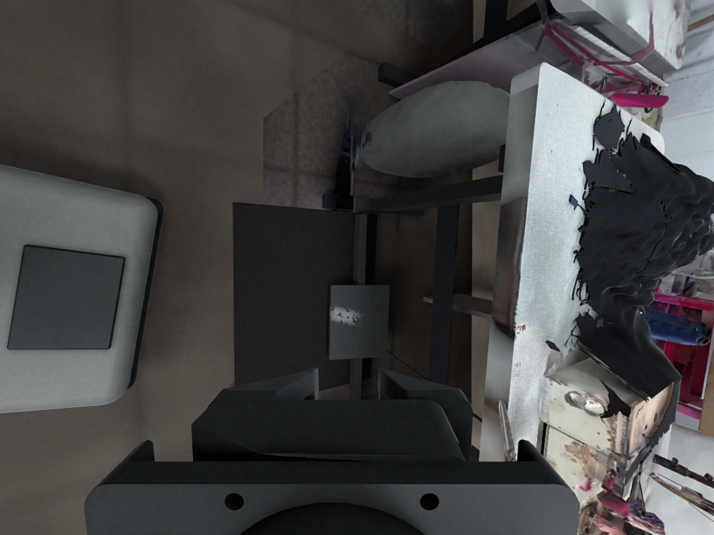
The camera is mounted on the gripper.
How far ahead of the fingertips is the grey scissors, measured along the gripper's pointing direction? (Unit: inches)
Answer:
8.9
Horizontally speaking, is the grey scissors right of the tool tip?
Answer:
Yes
